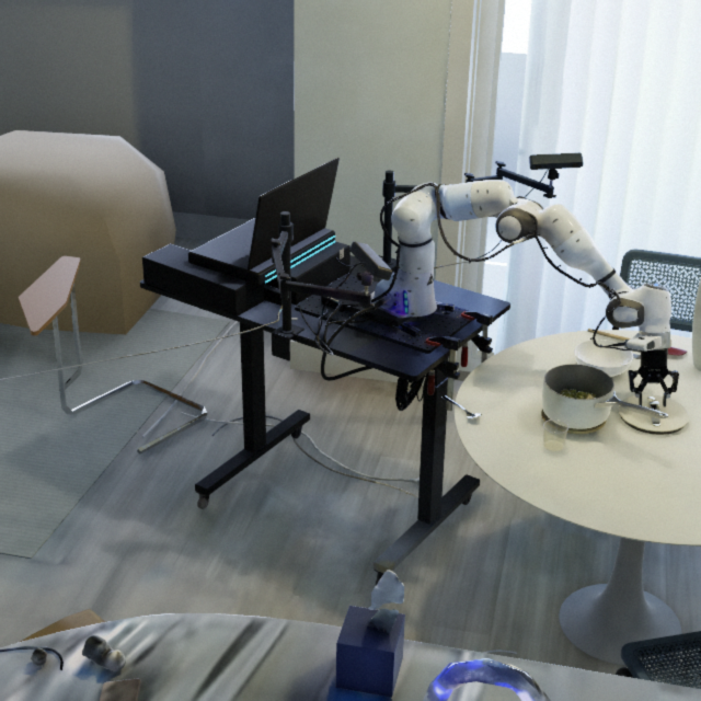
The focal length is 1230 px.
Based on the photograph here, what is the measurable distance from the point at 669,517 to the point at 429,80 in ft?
6.969

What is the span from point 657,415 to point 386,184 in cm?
128.1

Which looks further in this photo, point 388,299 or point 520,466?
point 388,299

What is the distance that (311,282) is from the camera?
4.022m

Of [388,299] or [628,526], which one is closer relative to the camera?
[628,526]

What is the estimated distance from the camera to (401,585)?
2.270 meters

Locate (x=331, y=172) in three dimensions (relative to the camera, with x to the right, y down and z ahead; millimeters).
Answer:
(-63, -584, 4035)

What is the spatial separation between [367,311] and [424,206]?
405mm

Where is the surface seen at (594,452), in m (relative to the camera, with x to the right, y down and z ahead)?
(0.675, 0.283, 3.401)

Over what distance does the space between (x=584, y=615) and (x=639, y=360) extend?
0.822m

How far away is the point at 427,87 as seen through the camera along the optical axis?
182.27 inches

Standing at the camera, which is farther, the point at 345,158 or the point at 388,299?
the point at 345,158

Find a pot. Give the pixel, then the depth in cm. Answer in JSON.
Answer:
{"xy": [561, 378], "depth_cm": 360.3}

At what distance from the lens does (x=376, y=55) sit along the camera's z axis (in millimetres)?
4617

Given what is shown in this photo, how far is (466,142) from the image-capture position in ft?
15.508

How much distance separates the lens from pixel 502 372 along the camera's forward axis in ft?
12.412

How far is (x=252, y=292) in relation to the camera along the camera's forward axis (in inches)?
155.09

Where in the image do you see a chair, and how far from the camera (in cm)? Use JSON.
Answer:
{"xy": [677, 322], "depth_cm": 439.5}

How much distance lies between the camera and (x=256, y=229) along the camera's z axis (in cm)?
380.2
